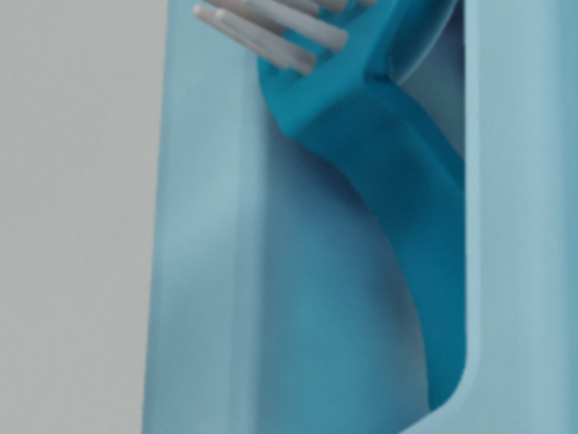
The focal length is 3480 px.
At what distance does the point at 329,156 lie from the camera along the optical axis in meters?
0.421

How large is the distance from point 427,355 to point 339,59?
1.51 inches

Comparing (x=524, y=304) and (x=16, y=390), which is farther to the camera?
(x=16, y=390)

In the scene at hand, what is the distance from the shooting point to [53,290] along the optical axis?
681 mm

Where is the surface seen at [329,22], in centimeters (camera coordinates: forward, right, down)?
(42.1, 0.5, -2.4)

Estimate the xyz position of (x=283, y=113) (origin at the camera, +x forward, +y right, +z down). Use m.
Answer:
(0.422, -0.001, -0.013)

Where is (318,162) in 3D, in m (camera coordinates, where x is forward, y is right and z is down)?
(0.433, 0.004, -0.007)

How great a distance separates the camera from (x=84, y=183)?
688 millimetres

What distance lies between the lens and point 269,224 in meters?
0.423

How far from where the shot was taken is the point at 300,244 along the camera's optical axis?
424 millimetres

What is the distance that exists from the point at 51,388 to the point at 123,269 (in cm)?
2.7

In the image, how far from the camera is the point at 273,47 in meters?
0.417

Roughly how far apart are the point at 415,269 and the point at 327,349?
0.60 inches

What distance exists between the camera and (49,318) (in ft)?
2.224

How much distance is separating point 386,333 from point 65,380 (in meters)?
0.245

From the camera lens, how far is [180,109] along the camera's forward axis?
449mm

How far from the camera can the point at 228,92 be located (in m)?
0.440

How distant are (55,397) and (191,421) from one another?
251 mm

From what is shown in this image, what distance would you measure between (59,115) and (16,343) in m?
0.052
